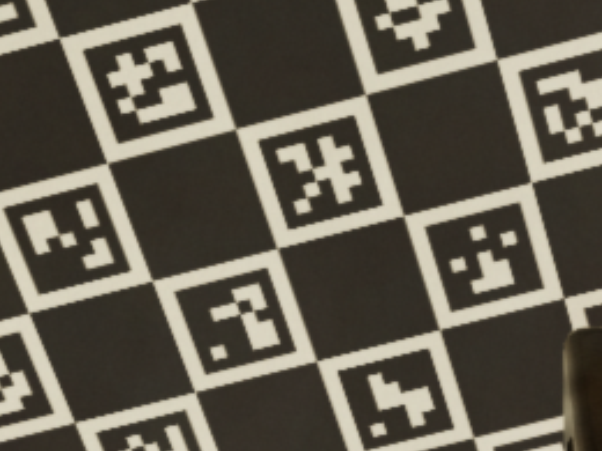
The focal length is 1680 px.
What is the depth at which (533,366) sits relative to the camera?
0.859ft

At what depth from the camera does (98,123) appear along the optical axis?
0.25m

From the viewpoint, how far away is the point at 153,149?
25.3 cm

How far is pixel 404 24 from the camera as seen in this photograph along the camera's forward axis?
0.24m

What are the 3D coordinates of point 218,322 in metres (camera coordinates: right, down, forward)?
(-0.013, 0.015, 0.263)

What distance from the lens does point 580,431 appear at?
14.2 centimetres

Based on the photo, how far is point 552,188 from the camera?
25.0 cm

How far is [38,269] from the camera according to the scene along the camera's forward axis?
10.32 inches

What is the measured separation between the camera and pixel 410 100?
247 mm

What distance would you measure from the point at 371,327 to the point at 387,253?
0.01 meters

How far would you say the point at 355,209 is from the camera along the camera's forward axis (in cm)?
25.4

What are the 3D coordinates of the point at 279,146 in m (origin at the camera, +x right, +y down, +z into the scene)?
(-0.003, -0.012, 0.251)

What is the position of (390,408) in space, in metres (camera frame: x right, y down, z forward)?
(0.014, 0.029, 0.267)
